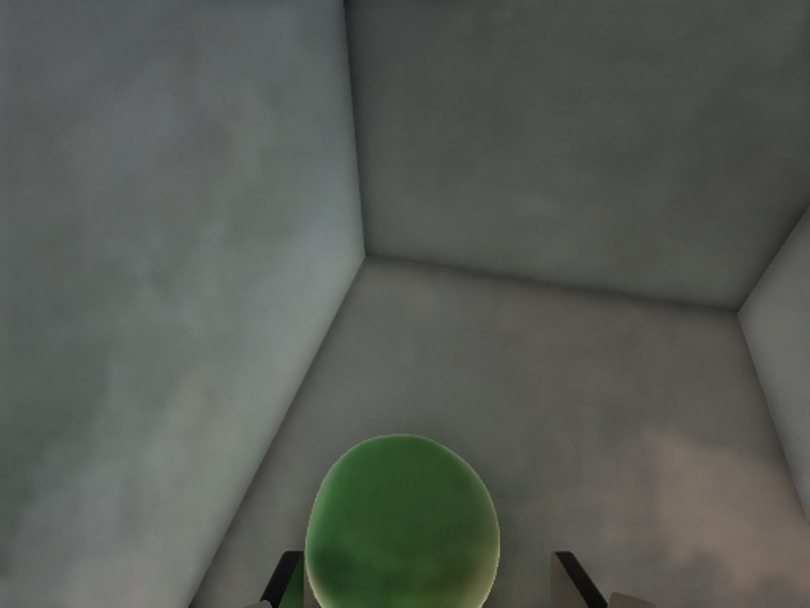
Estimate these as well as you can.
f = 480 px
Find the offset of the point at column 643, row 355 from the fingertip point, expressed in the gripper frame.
It's 0.127 meters to the right, 0.056 meters up and 0.110 meters forward.
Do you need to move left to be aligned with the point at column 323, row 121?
yes
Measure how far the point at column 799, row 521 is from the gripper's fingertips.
approx 0.167 meters
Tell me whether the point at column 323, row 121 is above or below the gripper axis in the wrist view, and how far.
Roughly 0.173 meters up.
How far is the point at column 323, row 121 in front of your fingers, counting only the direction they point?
The point at column 323, row 121 is 0.072 meters ahead.
